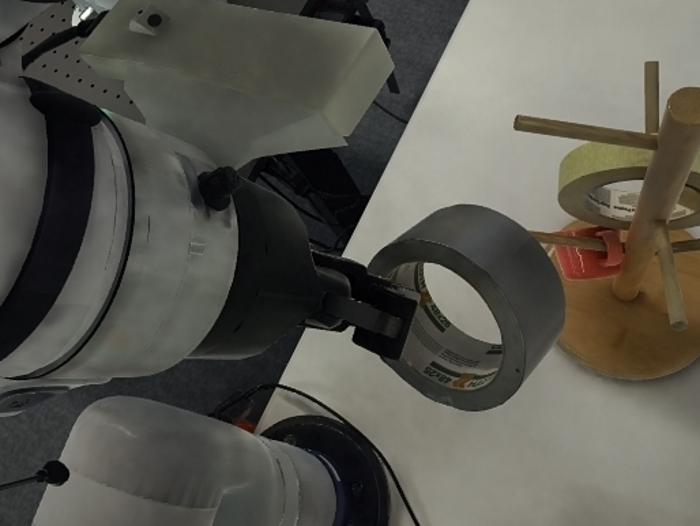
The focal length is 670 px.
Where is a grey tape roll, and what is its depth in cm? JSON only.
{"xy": [500, 250], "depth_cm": 33.8}
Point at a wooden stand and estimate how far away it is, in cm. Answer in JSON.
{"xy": [670, 296], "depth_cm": 39.3}
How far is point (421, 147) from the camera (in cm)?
76.2
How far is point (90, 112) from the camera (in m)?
0.194
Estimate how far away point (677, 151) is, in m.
0.358
